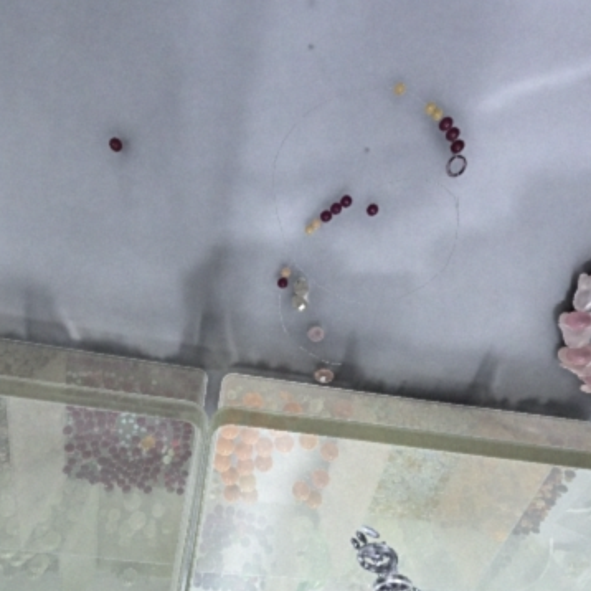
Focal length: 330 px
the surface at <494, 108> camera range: 12.9 cm
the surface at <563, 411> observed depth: 16.6 cm
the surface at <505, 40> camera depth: 12.5 cm
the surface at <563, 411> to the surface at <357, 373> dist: 9.8 cm
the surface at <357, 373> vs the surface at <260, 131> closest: The surface at <260, 131>
